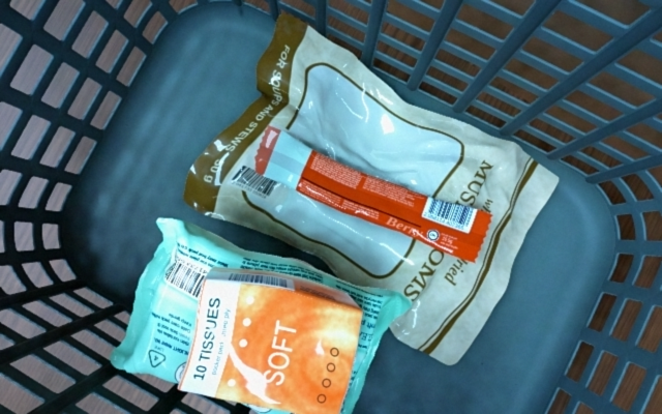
Prompt: Estimate the distance from the camera to the point at (533, 333).
Response: 12.8 inches

Prompt: i need the depth for the point at (26, 108)
Response: 10.1 inches

Prompt: Checking: how far is the red packet seen at (368, 190) from my camera right now?
Response: 11.6 inches

Prompt: how far the red packet seen at (368, 190) from the grey plastic basket seen at (169, 122)
Response: 6.2 inches

